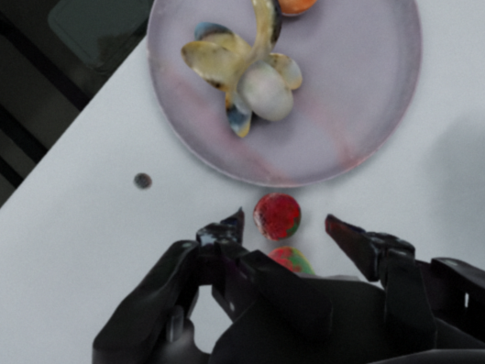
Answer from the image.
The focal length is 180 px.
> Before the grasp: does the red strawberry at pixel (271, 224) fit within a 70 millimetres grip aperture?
Yes
